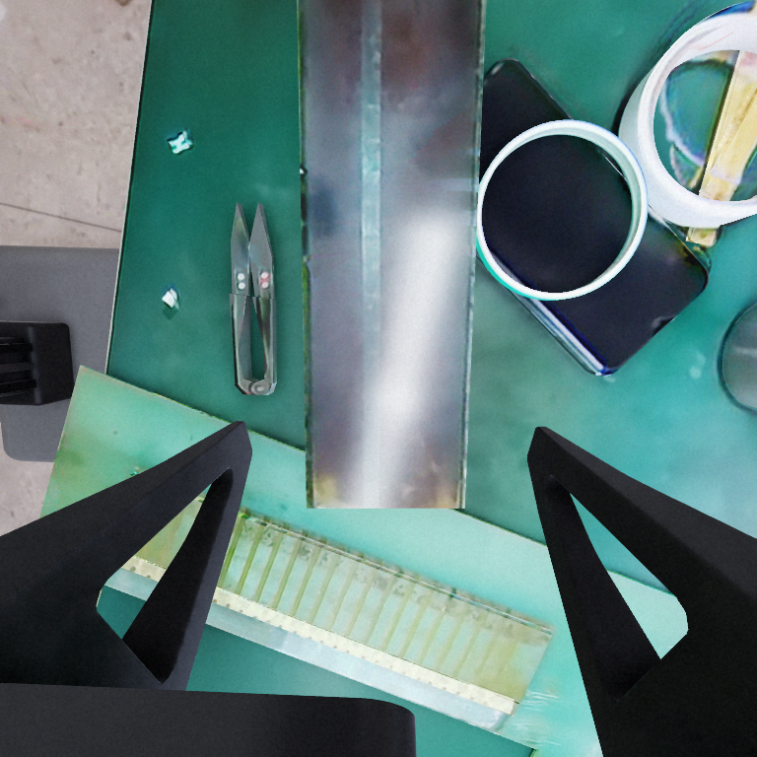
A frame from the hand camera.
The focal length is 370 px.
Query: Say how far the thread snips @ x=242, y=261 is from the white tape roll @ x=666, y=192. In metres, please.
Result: About 0.211 m
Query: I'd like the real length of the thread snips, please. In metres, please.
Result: About 0.085 m
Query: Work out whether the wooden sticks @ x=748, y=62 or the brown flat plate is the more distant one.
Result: The wooden sticks
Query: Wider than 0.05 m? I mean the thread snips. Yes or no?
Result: No
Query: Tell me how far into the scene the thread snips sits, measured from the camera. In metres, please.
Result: About 0.200 m
